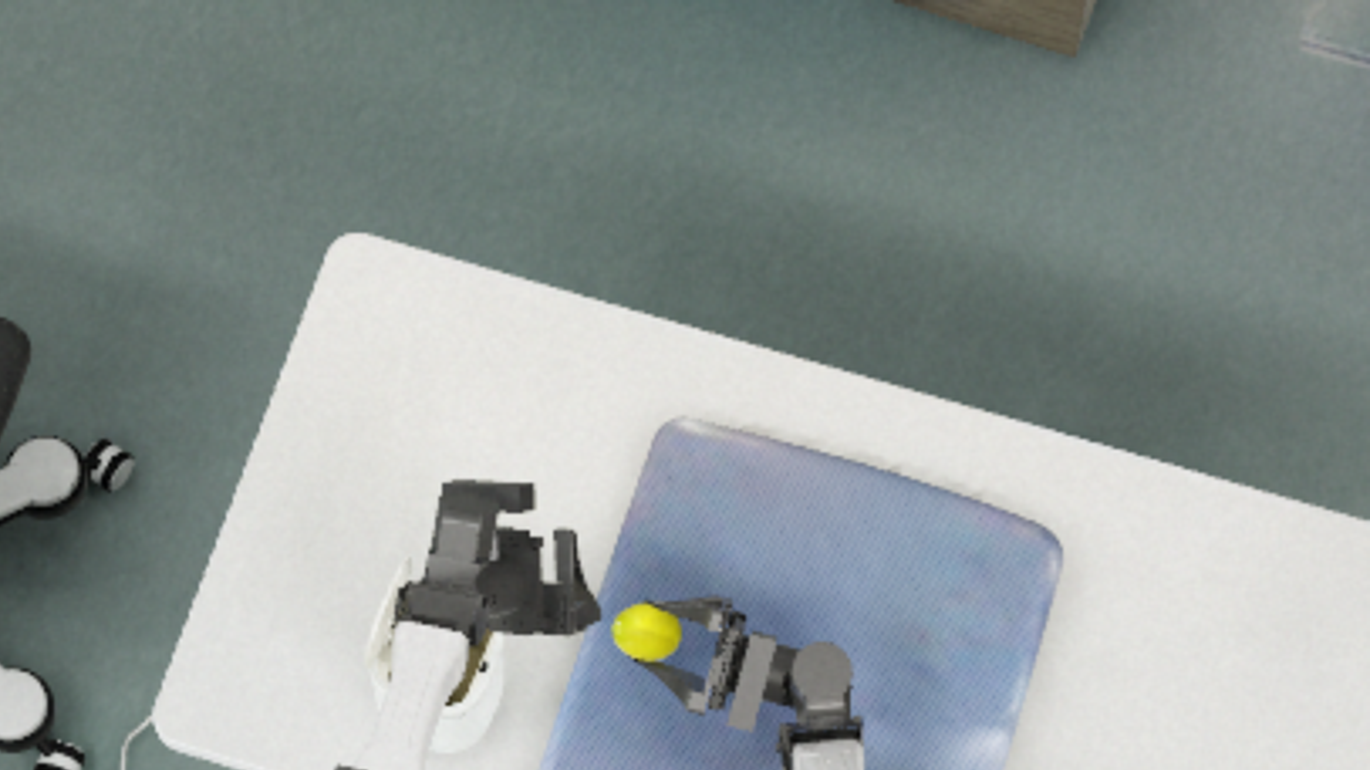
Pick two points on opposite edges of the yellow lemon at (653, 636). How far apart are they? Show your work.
Physical size ≈ 7.0 cm
Endpoints: (614, 620), (678, 646)
Apparent size = sqrt((678 - 614)^2 + (646 - 620)^2) = 69 px
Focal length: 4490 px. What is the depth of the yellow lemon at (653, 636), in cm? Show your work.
Depth = focal length * physical size / apparent size = 4490 * 7.0 / 69 = 455.5 cm
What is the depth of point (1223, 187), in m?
5.47
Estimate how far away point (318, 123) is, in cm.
553.7
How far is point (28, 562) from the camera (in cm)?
533.5
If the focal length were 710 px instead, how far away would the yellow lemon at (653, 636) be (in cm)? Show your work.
Depth = focal length * physical size / apparent size = 710 * 7.0 / 69 = 72.0 cm
